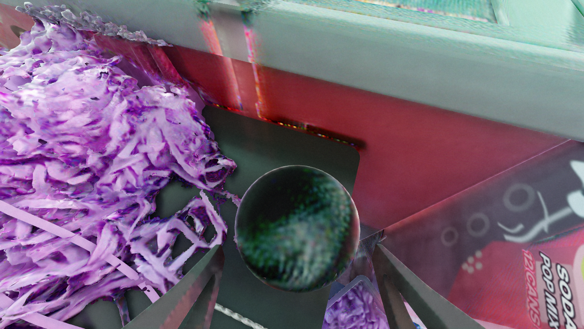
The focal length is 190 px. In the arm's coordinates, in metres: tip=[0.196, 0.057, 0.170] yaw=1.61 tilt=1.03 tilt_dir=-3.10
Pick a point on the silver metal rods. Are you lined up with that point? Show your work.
Silver metal rods: pixel (242, 320)
Going straight down, the gripper lands at: (294, 262)
Offset right in the image ≈ -0.057 m
Offset up in the image ≈ -0.056 m
Image right, in the arm's axes = (cos(yaw), sin(yaw)) = (cos(1.61), sin(1.61)) = (-0.039, 0.999)
Image up, in the arm's axes = (-sin(yaw), cos(yaw)) = (-0.999, -0.039)
Move = offset right × image right + offset up × image up = -0.057 × (-0.039, 0.999) + (-0.056) × (-0.999, -0.039) = (0.058, -0.055) m
Target = tip + move = (0.196, 0.057) + (0.058, -0.055) = (0.254, 0.002) m
Distance to move = √(0.058² + (-0.055)²) = 0.080 m
Lined up (within 0.02 m)? 0.080 ≥ 0.02, so no
